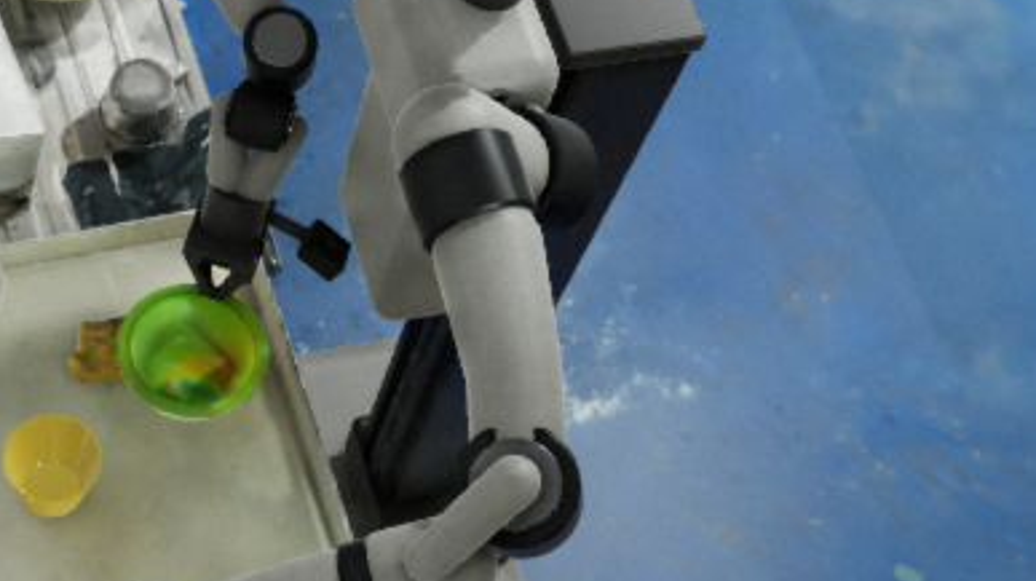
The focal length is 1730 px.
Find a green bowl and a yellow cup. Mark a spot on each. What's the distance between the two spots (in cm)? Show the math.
Green bowl: pixel (188, 362), depth ≈ 164.4 cm
Yellow cup: pixel (54, 429), depth ≈ 160.0 cm
Offset in the image plane ≈ 13.7 cm
Depth offset = 164.4 − 160.0 = 4.4 cm
Distance = √(offset in the image plane² + depth offset²) = √(13.7² + 4.4²) = 14.4 cm
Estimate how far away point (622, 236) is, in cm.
282.1
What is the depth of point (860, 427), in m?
2.714
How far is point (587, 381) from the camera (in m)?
2.695
